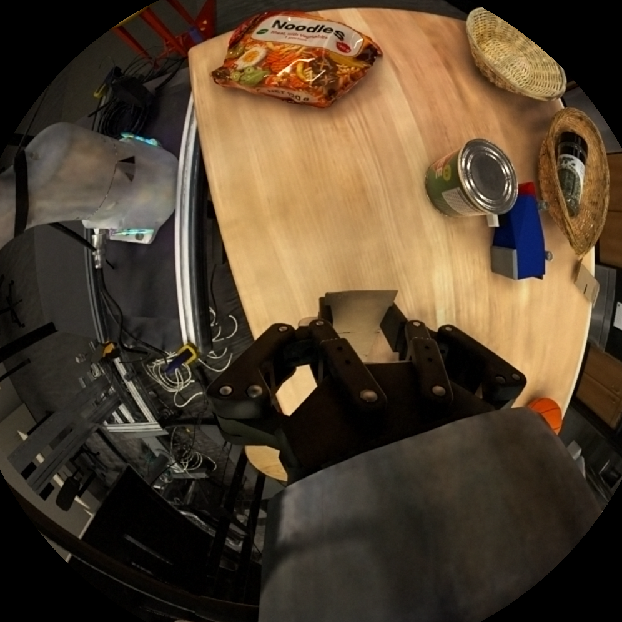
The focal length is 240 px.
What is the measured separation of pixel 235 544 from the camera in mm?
953

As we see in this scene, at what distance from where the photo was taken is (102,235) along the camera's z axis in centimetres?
27.0

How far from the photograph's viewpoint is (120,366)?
1198 millimetres

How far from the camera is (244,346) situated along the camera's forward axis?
138.7cm

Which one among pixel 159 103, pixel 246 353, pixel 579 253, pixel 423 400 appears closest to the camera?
pixel 423 400

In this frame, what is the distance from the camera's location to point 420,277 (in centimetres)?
23.9

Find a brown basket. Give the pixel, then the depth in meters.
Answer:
(546,182), 0.159 meters

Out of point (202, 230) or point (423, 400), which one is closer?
point (423, 400)

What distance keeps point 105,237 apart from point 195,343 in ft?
0.784

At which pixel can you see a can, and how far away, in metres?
(475, 183), 0.143 metres

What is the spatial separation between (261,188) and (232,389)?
20.9cm

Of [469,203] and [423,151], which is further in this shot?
[423,151]

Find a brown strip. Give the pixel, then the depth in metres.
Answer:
[582,274], 0.214 metres

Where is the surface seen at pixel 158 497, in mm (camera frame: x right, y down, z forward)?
(-662, 802, 672)

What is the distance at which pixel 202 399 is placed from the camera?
5.035ft

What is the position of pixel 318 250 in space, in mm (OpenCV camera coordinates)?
(7, -61, 236)

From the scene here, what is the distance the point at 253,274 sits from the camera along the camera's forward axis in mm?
246

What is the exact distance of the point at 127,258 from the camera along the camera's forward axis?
0.344 meters

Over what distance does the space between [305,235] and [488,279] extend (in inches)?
8.72

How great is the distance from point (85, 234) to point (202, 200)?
27.9 cm
